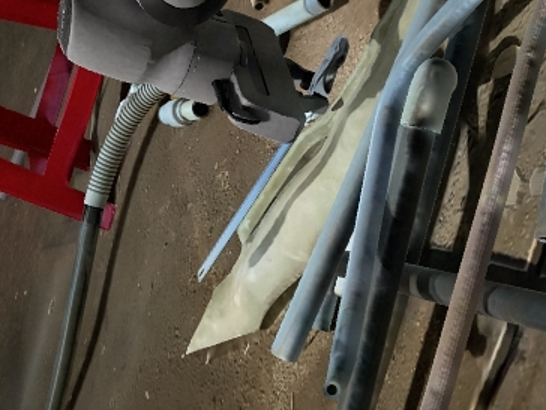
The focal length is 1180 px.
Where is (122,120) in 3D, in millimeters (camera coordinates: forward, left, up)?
(1876, 239, 134)

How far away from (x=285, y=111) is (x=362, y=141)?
0.283 ft

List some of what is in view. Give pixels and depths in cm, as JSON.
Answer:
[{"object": "plastic pipe", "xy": [144, 95], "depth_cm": 184.8}, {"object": "long brown tube", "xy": [485, 242], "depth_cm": 92.6}]

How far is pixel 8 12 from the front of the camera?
1890 millimetres

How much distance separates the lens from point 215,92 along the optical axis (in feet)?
3.941

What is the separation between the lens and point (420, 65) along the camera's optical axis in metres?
1.072

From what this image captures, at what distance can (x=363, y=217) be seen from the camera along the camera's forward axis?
1053 millimetres

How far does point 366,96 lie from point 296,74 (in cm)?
8.3

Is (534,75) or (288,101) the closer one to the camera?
(534,75)

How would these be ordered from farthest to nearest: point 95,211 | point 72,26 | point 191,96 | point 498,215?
1. point 95,211
2. point 191,96
3. point 72,26
4. point 498,215

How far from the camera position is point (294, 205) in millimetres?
1378

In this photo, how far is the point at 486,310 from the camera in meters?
0.938

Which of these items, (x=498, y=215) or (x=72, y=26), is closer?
(x=498, y=215)

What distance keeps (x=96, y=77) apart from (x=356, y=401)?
1024 mm

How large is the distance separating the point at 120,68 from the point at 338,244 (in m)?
0.281

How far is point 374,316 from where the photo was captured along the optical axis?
1057 mm

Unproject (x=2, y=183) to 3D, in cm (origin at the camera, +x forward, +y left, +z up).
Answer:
(196.5, 44.9, 3.5)

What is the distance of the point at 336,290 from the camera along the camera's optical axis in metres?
1.262
